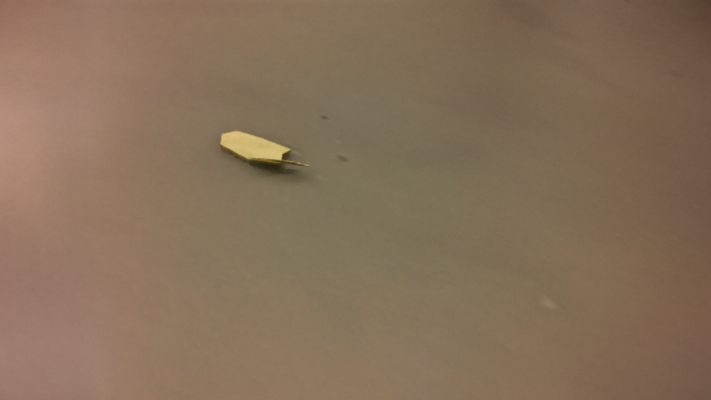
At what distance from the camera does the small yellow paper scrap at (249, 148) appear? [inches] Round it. 14
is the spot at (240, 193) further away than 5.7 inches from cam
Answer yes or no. Yes.
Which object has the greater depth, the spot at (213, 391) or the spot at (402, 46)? spot at (402, 46)
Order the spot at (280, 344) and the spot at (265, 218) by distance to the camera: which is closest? spot at (280, 344)
